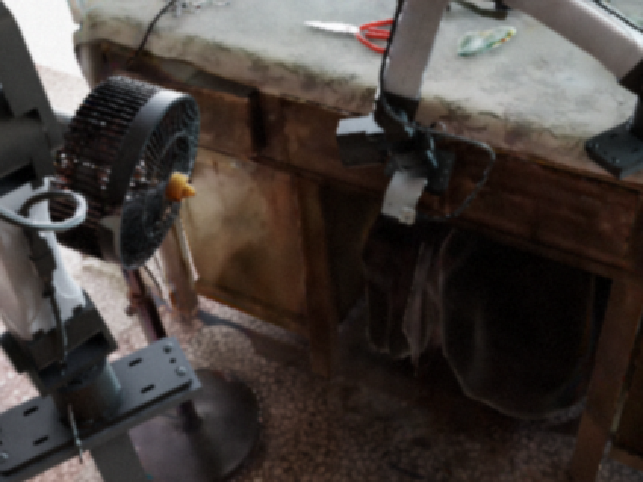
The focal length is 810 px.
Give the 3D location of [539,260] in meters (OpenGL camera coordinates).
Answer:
(0.410, -0.037, -1.505)

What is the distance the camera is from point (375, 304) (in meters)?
1.806

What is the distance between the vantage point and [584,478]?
1.690m

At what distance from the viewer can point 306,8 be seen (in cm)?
146.4

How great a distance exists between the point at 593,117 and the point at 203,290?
1.121m

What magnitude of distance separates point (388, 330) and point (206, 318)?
50.9 cm

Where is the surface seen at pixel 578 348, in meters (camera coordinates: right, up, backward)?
(0.509, -0.212, -1.590)

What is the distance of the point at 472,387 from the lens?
5.798 feet

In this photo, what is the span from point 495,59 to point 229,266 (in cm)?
85.8

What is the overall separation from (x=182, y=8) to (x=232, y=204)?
0.433 m

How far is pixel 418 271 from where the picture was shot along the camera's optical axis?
155.9 centimetres

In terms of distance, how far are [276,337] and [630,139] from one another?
1160 millimetres

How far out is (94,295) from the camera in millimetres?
2196

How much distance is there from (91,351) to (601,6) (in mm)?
717

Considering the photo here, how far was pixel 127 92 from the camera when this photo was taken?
1.092 m

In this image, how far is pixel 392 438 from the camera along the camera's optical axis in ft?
5.952

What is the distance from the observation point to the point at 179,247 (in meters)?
1.968

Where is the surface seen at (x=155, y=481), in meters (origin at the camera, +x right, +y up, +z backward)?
(-0.346, -0.503, -1.778)

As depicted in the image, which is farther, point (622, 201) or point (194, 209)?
point (194, 209)
